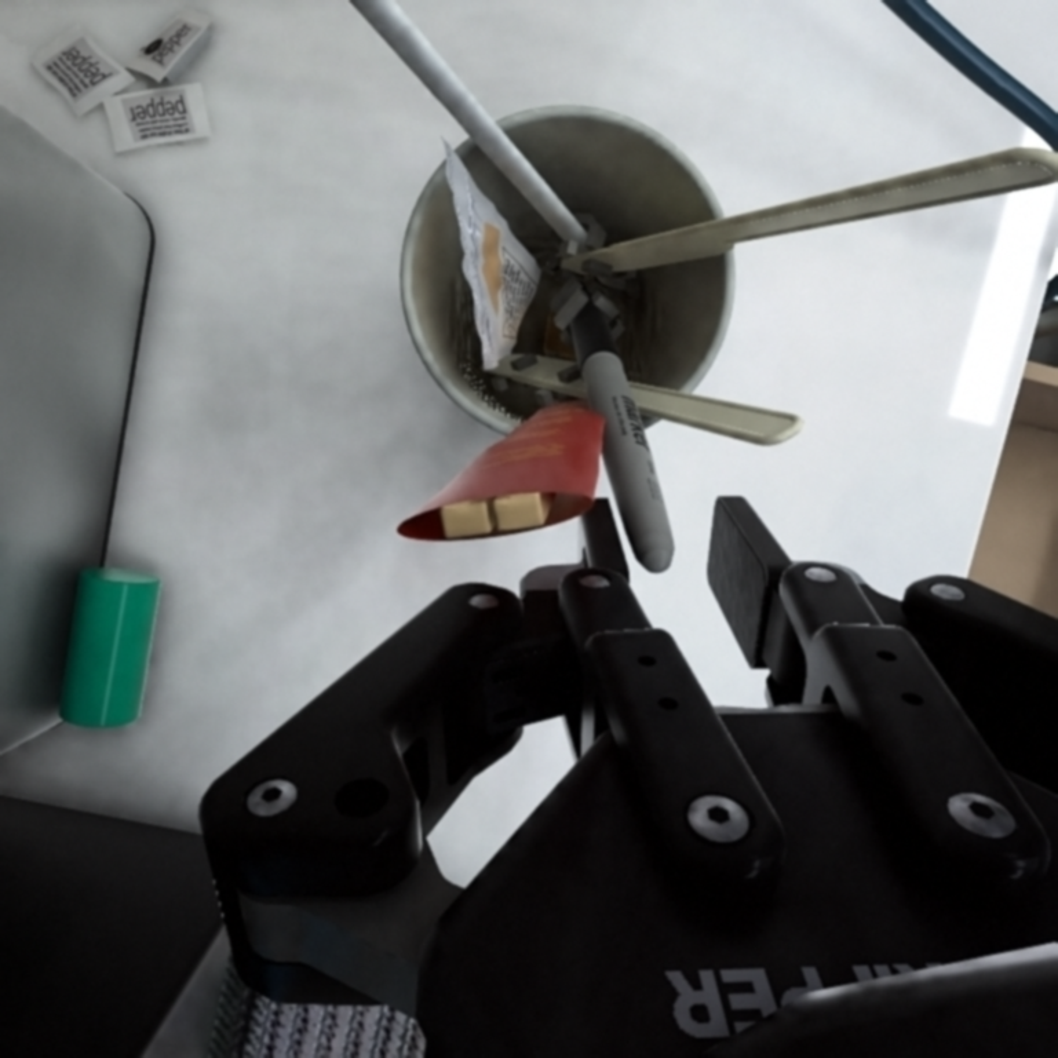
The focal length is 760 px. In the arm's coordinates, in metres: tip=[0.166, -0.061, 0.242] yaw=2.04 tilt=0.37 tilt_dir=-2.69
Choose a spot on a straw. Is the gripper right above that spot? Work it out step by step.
Straw: pixel (416, 46)
Where the gripper would land: (584, 510)
Error right in the image: about -0.050 m
Error up in the image: about 0.106 m
Image right, in the arm's axes = (cos(yaw), sin(yaw)) = (cos(2.04), sin(2.04)) = (-0.452, 0.892)
Image up, in the arm's axes = (-sin(yaw), cos(yaw)) = (-0.892, -0.452)
Move = error right * image right + error up * image up = -0.050 * (-0.452, 0.892) + 0.106 * (-0.892, -0.452) = (-0.072, -0.093) m
Target = tip + move = (0.166, -0.061) + (-0.072, -0.093) = (0.094, -0.154) m
Distance to move = sqrt((-0.072)^2 + (-0.093)^2) = 0.118 m
Lined up (within 0.02 m)? 0.118 >= 0.02, so no
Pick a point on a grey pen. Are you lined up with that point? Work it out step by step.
Grey pen: pixel (616, 453)
Where the gripper would land: (584, 510)
Error right in the image: about -0.008 m (measured parallel to the ground, though from here the point appears right of the landing spot)
Error up in the image: about 0.020 m
Image right, in the arm's axes = (cos(yaw), sin(yaw)) = (cos(2.04), sin(2.04)) = (-0.452, 0.892)
Image up, in the arm's axes = (-sin(yaw), cos(yaw)) = (-0.892, -0.452)
Move = error right * image right + error up * image up = -0.008 * (-0.452, 0.892) + 0.020 * (-0.892, -0.452) = (-0.014, -0.016) m
Target = tip + move = (0.166, -0.061) + (-0.014, -0.016) = (0.152, -0.077) m
Distance to move = sqrt((-0.014)^2 + (-0.016)^2) = 0.021 m
Lined up (within 0.02 m)? 0.021 >= 0.02, so no
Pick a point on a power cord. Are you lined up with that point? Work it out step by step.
Power cord: pixel (920, 17)
Where the gripper would land: (584, 510)
Error right in the image: about 0.107 m
Error up in the image: about 0.164 m
Image right, in the arm's axes = (cos(yaw), sin(yaw)) = (cos(2.04), sin(2.04)) = (-0.452, 0.892)
Image up, in the arm's axes = (-sin(yaw), cos(yaw)) = (-0.892, -0.452)
Move = error right * image right + error up * image up = 0.107 * (-0.452, 0.892) + 0.164 * (-0.892, -0.452) = (-0.195, 0.021) m
Target = tip + move = (0.166, -0.061) + (-0.195, 0.021) = (-0.029, -0.040) m
Distance to move = sqrt((-0.195)^2 + 0.021^2) = 0.196 m
Lined up (within 0.02 m)? 0.196 >= 0.02, so no
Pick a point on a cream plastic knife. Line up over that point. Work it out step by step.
Cream plastic knife: pixel (715, 418)
Where the gripper would land: (584, 510)
Error right in the image: about 0.017 m
Error up in the image: about 0.027 m
Image right, in the arm's axes = (cos(yaw), sin(yaw)) = (cos(2.04), sin(2.04)) = (-0.452, 0.892)
Image up, in the arm's axes = (-sin(yaw), cos(yaw)) = (-0.892, -0.452)
Move = error right * image right + error up * image up = 0.017 * (-0.452, 0.892) + 0.027 * (-0.892, -0.452) = (-0.032, 0.003) m
Target = tip + move = (0.166, -0.061) + (-0.032, 0.003) = (0.134, -0.058) m
Distance to move = sqrt((-0.032)^2 + 0.003^2) = 0.032 m
Lined up before the move (within 0.02 m)? 0.032 >= 0.02, so no
